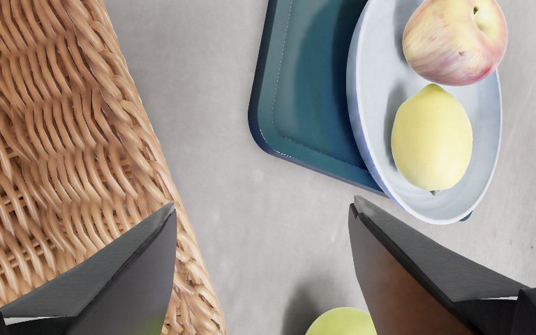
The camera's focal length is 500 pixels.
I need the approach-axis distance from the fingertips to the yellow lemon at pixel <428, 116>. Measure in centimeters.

21 cm

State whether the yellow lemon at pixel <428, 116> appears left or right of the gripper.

Right

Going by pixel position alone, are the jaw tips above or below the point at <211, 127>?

Below

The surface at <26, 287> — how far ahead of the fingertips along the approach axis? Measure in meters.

0.06 m

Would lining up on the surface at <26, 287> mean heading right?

No

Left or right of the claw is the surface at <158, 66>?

Left

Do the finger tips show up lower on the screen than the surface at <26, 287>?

No

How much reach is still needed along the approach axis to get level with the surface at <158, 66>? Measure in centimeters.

15 cm

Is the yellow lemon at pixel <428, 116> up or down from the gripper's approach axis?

Down

